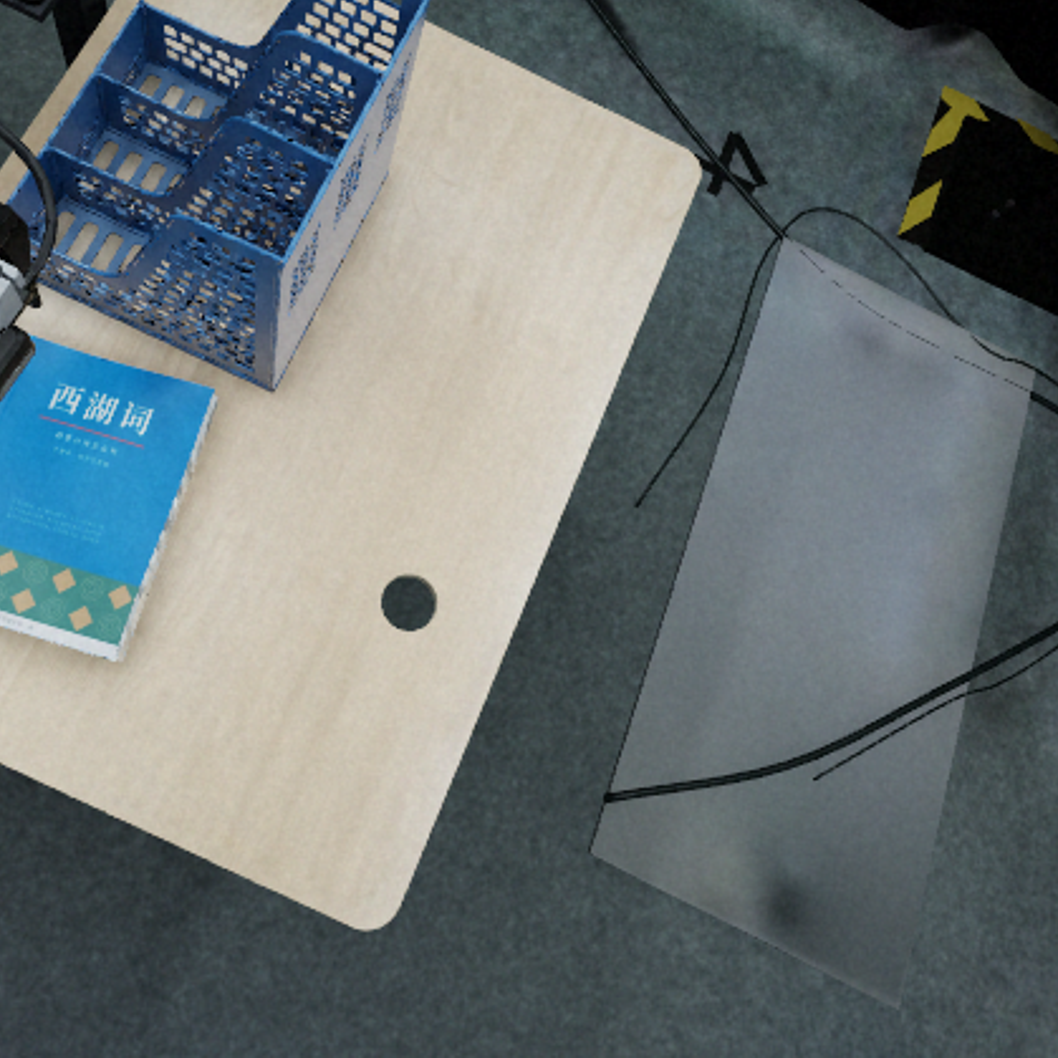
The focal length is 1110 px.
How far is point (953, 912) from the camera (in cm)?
154.4
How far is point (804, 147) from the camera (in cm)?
187.6
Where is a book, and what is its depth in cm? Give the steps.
Pixel: (94, 531)
Edge pixels: (15, 631), (114, 361)
Size in the image = sqrt((114 - 15)^2 + (631 - 361)^2) = 288 px
Real size: about 23.3 cm
Distance = focal length * real size / size in the image = 1110 * 23.3 / 288 = 89.8 cm
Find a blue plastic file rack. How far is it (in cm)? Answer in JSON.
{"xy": [276, 339], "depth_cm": 86.8}
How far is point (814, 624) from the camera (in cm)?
162.0
